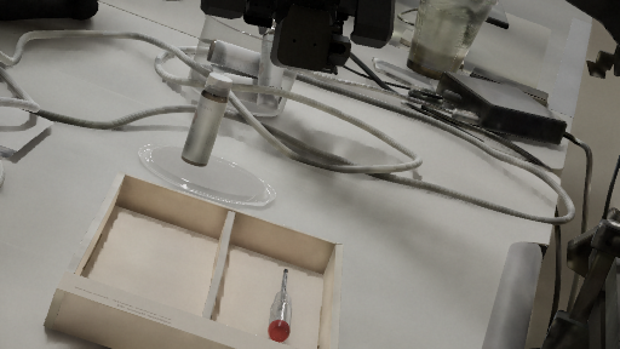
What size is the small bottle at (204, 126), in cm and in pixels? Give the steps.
Physical span ≈ 6.3 cm
Opposite edges: (192, 164), (215, 95)
Span in pixels = √((215 − 192)² + (164 − 95)²) = 73 px
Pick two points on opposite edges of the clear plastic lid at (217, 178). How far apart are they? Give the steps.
Physical span ≈ 12.2 cm
Opposite edges: (138, 152), (274, 197)
Span in pixels = √((274 − 138)² + (197 − 152)²) = 143 px
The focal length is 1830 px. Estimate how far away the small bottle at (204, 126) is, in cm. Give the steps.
Depth = focal length × physical span / span in pixels = 1830 × 6.3 / 73 = 157.9 cm
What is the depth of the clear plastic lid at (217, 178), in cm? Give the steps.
Depth = focal length × physical span / span in pixels = 1830 × 12.2 / 143 = 156.1 cm
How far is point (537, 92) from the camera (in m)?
2.351
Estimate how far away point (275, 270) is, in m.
1.369
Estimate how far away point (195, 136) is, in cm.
153.5
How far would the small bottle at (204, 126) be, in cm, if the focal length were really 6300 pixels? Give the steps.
Depth = focal length × physical span / span in pixels = 6300 × 6.3 / 73 = 543.7 cm
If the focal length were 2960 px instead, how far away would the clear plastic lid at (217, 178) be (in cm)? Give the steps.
Depth = focal length × physical span / span in pixels = 2960 × 12.2 / 143 = 252.5 cm
